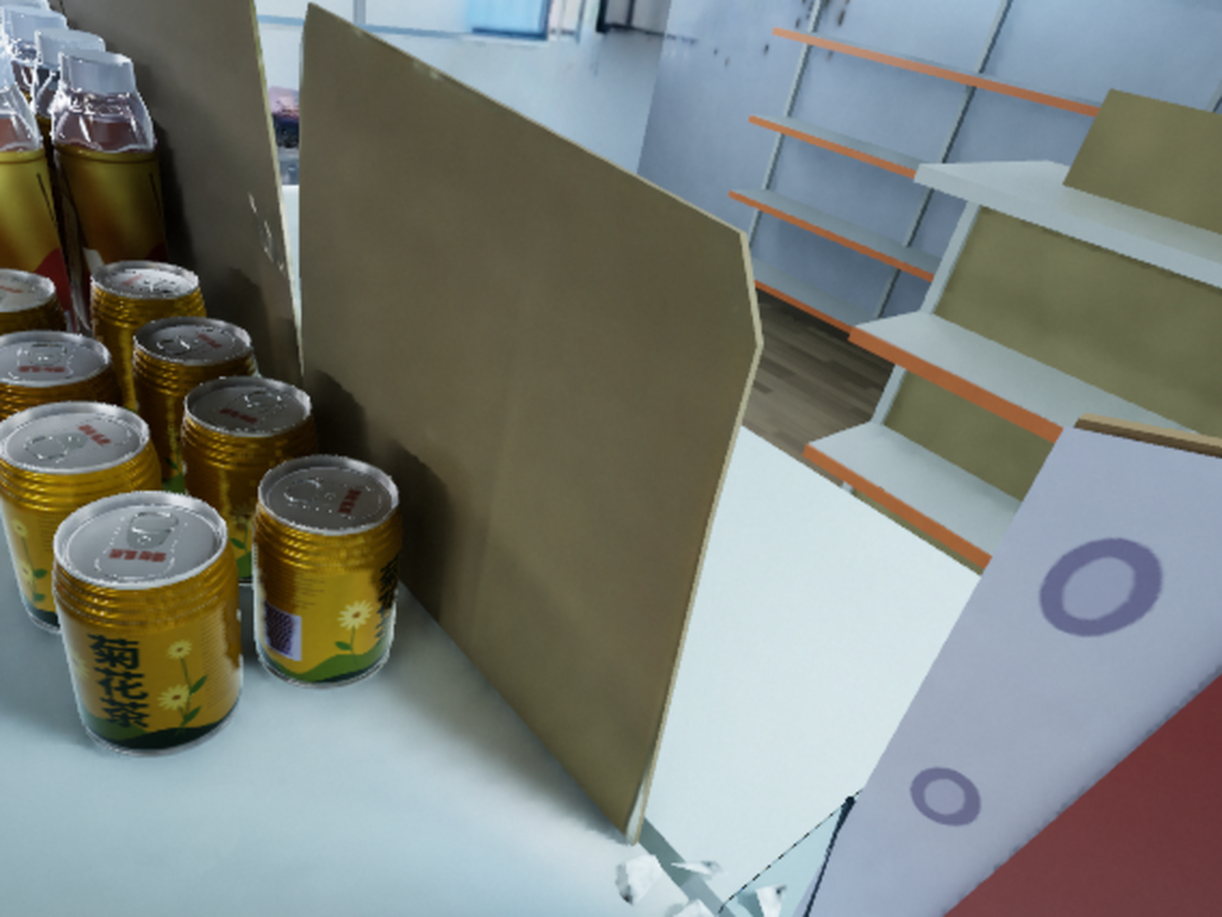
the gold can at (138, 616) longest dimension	10.7 centimeters.
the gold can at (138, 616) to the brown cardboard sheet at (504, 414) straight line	15.5 centimeters.
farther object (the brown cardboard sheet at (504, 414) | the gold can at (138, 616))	The brown cardboard sheet.
